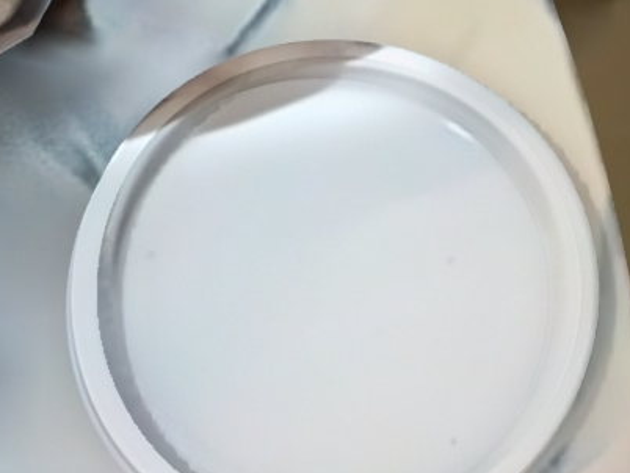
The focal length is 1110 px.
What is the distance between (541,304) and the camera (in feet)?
0.830

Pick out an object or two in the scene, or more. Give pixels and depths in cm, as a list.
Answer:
- white round lid (339, 270): 25.7 cm

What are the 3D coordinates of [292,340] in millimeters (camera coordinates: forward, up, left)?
(253, -24, 5)

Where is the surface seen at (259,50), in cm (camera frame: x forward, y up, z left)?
(26.4, 4.5, 1.3)

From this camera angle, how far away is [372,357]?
0.823 feet

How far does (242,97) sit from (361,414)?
8.1cm

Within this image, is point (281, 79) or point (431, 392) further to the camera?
point (281, 79)

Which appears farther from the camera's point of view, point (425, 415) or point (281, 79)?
point (281, 79)

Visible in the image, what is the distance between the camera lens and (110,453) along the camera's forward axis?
248 millimetres

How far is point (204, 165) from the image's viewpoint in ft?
0.867

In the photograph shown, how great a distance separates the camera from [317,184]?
10.33 inches

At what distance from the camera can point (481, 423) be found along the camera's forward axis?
246mm

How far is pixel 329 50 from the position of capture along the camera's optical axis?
10.41 inches

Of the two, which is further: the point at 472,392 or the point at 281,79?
the point at 281,79

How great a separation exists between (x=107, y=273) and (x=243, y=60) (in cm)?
6.0

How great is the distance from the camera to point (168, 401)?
9.83 inches

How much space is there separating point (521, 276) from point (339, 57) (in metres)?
0.067

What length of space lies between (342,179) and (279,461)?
0.067 metres
